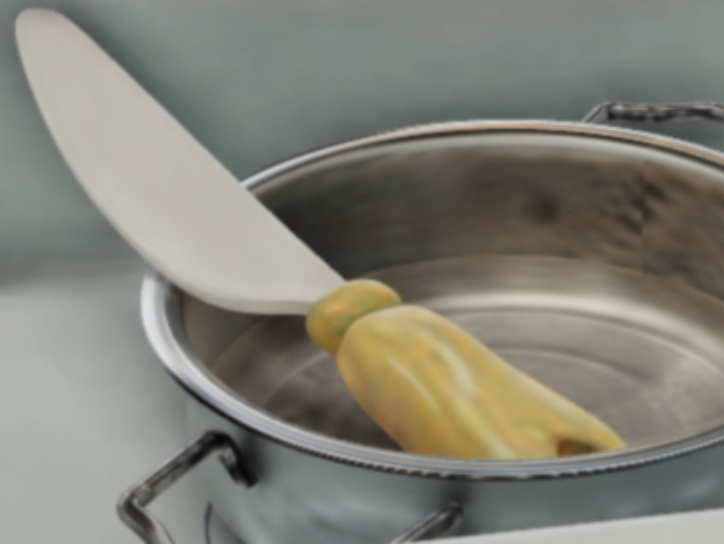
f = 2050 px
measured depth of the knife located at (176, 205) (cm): 29.8
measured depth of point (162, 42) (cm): 34.1
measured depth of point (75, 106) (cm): 31.1
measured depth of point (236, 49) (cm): 34.3
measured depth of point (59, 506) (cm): 29.2
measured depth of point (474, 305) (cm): 33.5
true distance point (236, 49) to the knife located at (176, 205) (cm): 5.4
